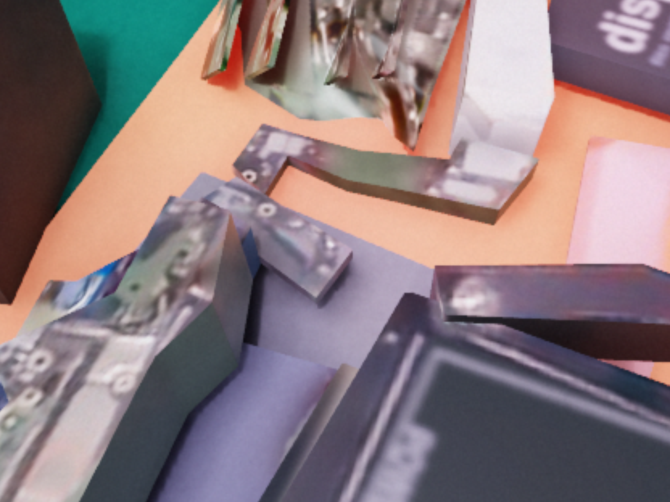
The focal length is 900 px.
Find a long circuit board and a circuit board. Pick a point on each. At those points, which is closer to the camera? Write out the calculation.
Long circuit board: at (461, 184), depth ≈ 20.6 cm
Circuit board: at (52, 486), depth ≈ 13.0 cm
Depths: 13.0 < 20.6
Closer: circuit board
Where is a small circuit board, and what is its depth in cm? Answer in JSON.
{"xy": [281, 238], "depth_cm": 18.9}
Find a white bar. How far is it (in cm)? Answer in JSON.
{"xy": [495, 60], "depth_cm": 20.6}
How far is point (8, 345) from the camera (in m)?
0.150
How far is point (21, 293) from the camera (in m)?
0.196
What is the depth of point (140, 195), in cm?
21.1
